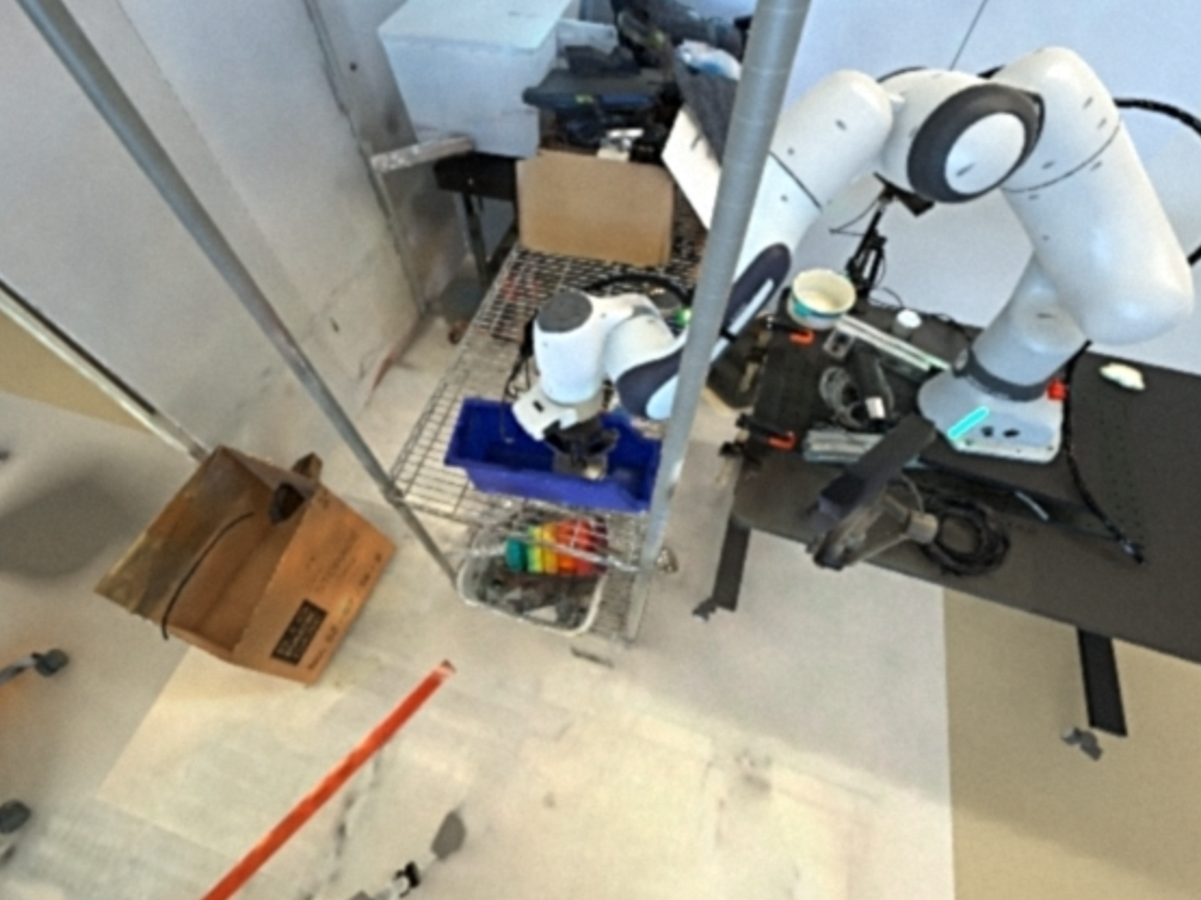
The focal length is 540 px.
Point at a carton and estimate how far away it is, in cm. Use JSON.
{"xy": [271, 591], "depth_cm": 123.6}
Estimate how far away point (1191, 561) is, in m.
0.881
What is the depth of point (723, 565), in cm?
156.5
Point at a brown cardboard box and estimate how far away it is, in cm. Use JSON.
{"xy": [626, 226], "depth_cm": 128.2}
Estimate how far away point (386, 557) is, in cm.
167.0
